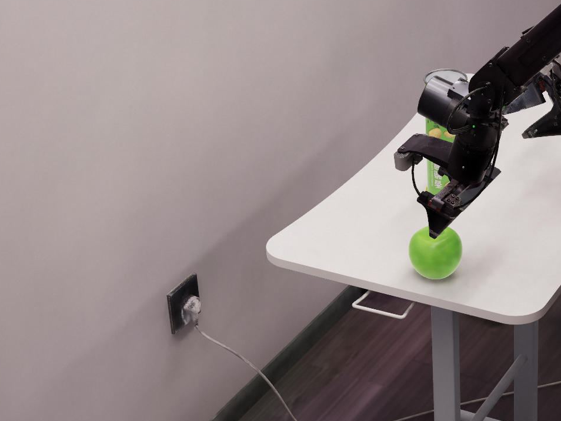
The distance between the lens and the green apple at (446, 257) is 7.7 feet.
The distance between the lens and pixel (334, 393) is 10.7 feet.
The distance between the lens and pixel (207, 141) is 9.5 feet.
